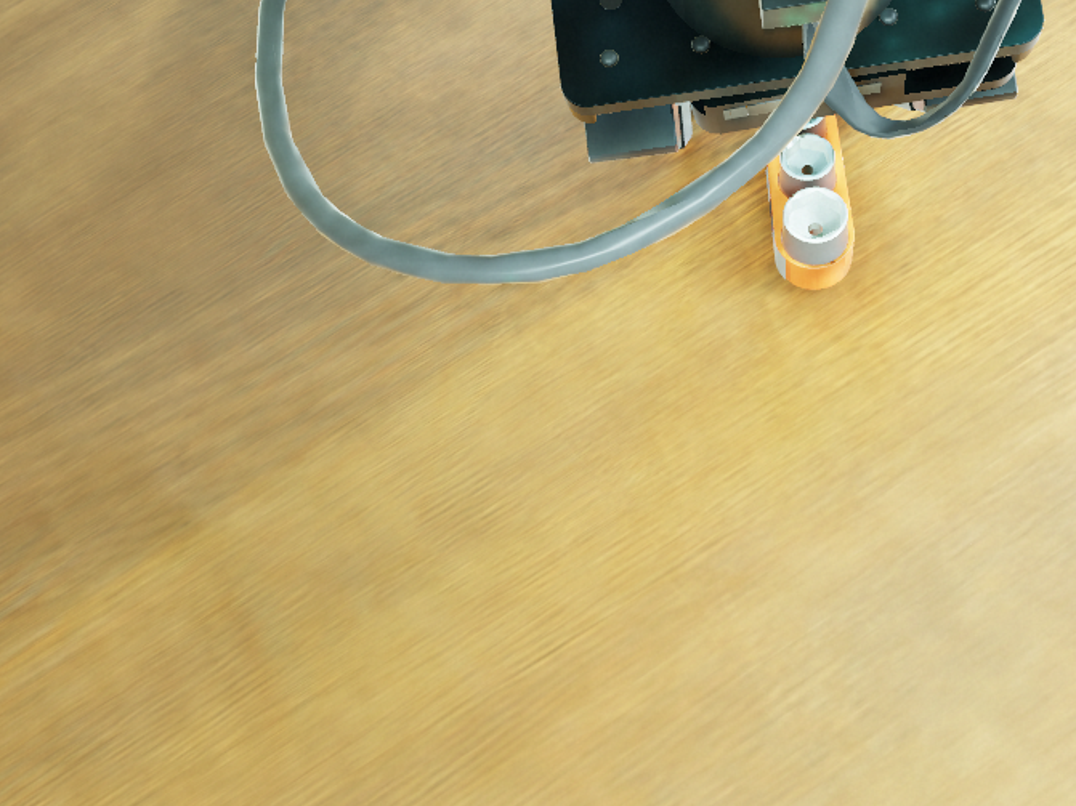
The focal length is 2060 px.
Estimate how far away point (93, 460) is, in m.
0.530
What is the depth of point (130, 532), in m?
0.519
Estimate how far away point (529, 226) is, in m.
0.540
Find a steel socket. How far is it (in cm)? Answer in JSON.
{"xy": [828, 228], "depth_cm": 50.7}
